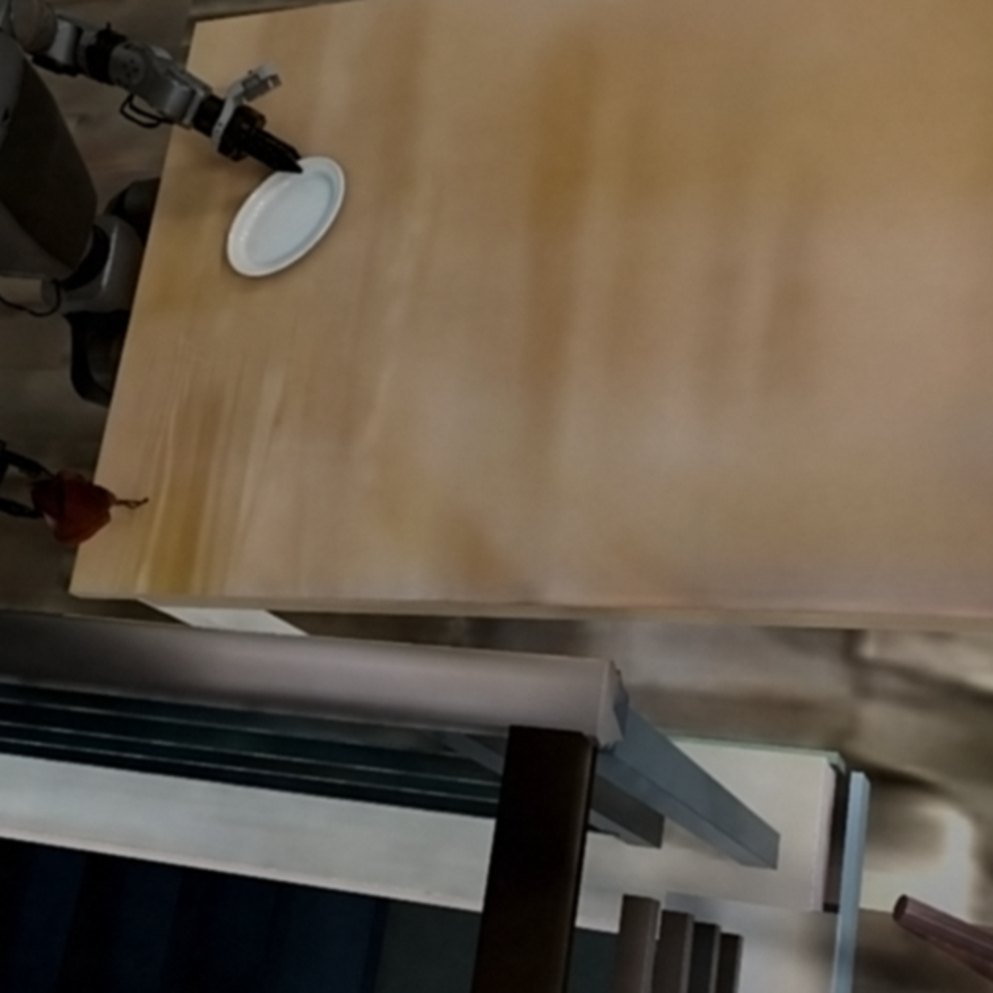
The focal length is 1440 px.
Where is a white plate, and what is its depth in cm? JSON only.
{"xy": [278, 230], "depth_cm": 176.3}
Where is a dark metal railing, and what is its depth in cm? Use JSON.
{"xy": [500, 722], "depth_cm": 116.8}
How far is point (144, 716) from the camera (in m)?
1.566
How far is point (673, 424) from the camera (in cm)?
149.9
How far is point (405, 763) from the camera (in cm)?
162.7
